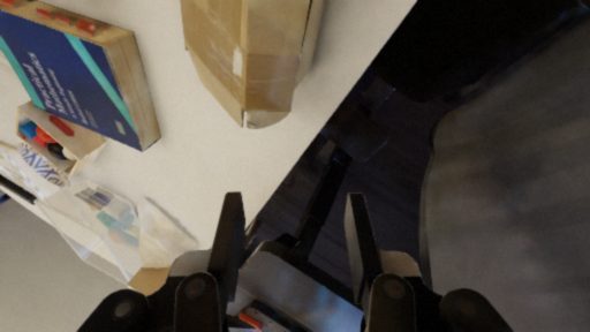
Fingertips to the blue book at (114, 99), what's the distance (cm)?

40.4 cm

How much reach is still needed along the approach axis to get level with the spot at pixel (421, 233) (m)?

0.160 m

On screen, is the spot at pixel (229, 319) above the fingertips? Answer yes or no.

No

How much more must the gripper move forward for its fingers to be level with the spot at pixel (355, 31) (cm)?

20.4 cm

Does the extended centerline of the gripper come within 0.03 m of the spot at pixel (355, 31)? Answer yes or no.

No

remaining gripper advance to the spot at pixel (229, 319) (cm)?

10.7 cm

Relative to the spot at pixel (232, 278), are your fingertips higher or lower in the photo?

Higher

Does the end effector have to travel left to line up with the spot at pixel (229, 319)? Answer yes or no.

Yes

